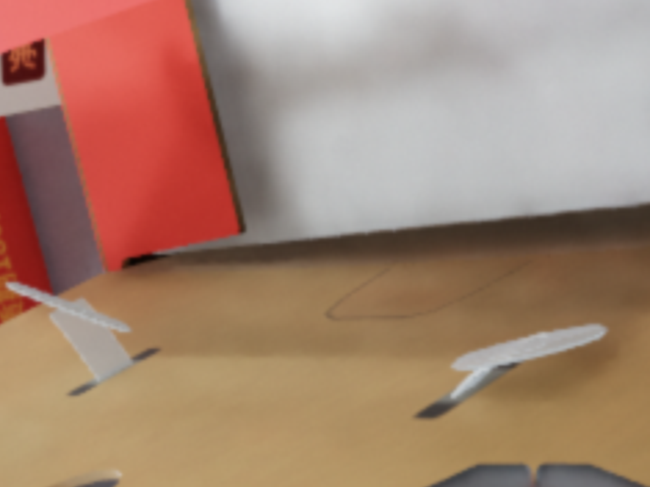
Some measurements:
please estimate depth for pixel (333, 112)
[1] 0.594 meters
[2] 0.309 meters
[2] 0.309 meters
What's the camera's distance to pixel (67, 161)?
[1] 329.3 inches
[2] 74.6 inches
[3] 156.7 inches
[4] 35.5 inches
[4] 35.5 inches
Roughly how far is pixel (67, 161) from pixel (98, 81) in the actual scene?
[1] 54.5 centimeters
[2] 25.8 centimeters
[1] 54.5 centimeters
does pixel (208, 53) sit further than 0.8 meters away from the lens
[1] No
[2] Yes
[1] No
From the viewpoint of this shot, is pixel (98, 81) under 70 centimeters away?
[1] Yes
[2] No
[1] Yes
